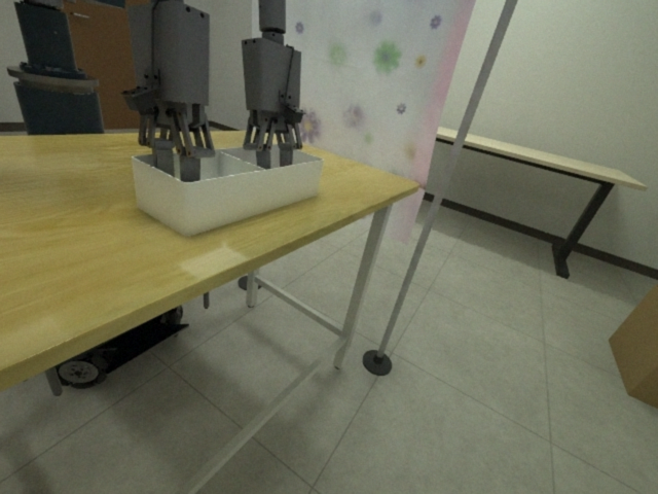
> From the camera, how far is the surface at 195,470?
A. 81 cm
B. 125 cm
A.
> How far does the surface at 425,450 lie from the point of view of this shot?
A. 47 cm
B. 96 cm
B.
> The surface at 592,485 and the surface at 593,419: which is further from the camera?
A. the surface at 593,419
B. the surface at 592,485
A.
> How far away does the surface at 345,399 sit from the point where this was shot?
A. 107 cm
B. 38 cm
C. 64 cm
A.
